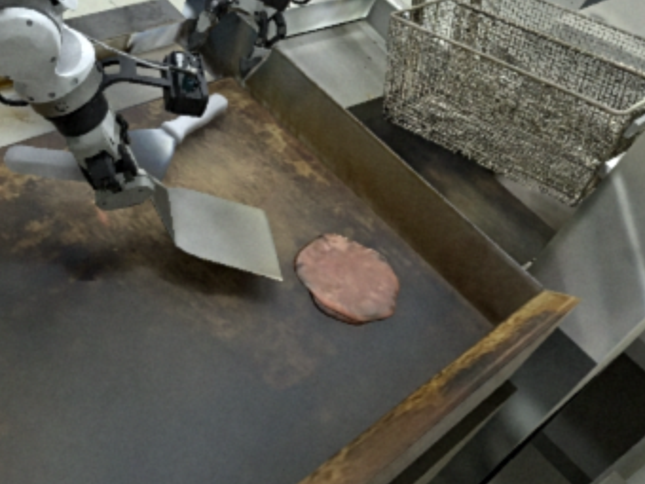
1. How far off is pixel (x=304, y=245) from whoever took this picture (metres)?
1.18
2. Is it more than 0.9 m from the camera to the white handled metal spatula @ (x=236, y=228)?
Yes
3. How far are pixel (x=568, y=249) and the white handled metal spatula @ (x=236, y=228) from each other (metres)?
0.42
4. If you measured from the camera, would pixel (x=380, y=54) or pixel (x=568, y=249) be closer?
pixel (x=568, y=249)
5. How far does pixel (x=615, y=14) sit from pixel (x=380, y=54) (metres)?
0.71
